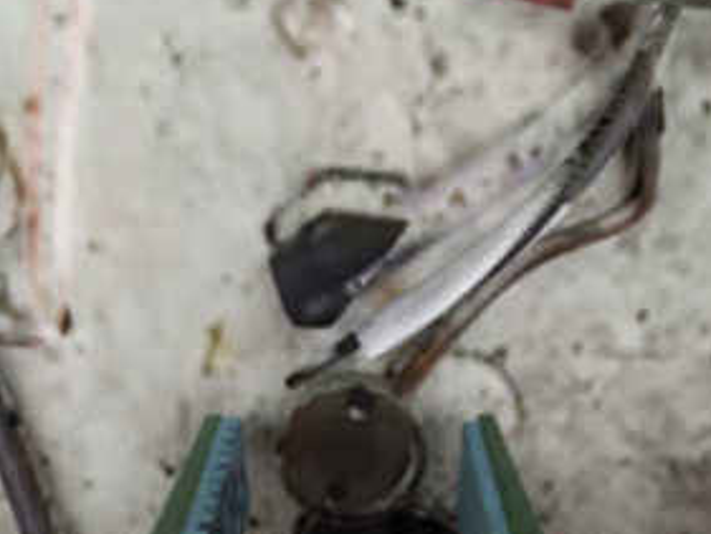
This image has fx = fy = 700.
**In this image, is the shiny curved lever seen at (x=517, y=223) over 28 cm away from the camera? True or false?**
False.

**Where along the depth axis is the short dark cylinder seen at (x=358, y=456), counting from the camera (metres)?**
0.146

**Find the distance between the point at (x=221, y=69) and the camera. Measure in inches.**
5.8

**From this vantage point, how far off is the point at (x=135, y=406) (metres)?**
0.156

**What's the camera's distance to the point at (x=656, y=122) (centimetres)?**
13.9

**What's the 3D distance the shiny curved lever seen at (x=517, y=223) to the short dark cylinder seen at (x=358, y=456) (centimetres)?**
5.9

